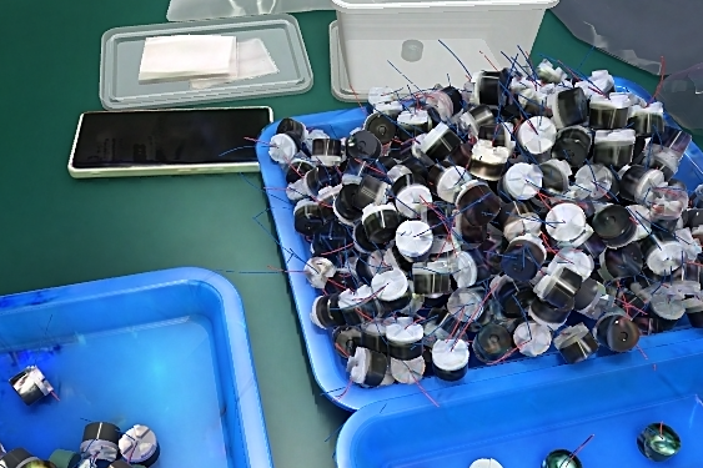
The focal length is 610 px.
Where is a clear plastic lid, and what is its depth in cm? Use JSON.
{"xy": [126, 68], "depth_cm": 56.4}
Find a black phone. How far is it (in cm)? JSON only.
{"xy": [122, 142], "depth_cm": 49.1}
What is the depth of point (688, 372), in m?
0.360
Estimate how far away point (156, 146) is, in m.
0.489
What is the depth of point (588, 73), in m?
0.569
